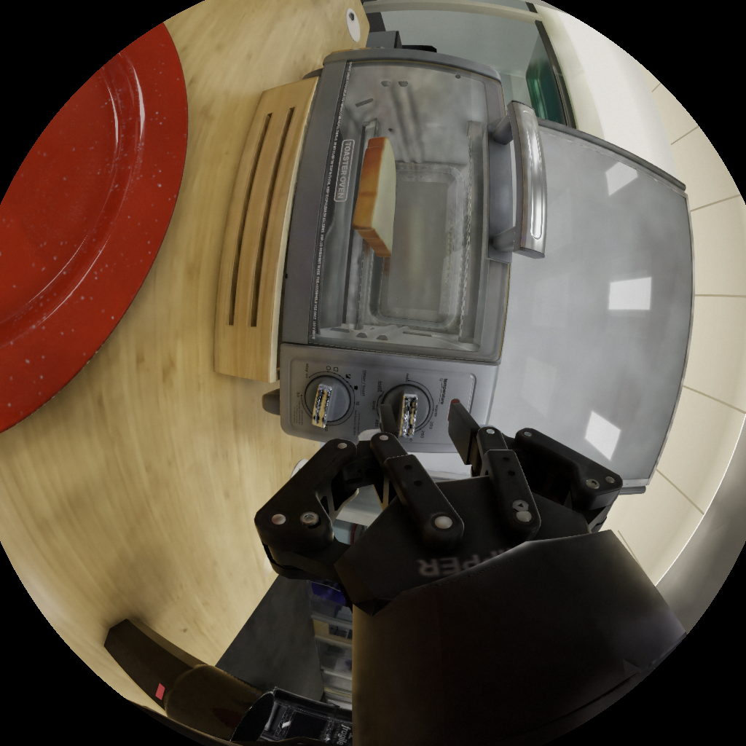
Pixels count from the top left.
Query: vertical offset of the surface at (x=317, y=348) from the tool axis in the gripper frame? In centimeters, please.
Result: up 3.3 centimeters
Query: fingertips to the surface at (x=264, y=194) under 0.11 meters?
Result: no
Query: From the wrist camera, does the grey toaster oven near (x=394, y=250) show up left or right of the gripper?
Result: left
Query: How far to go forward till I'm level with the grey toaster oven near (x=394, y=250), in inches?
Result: 2.1 inches
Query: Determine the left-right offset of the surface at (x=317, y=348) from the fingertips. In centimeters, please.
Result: left 7.0 centimeters
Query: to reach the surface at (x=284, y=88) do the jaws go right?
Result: no
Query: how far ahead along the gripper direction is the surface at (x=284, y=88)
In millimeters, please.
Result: 89 millimeters
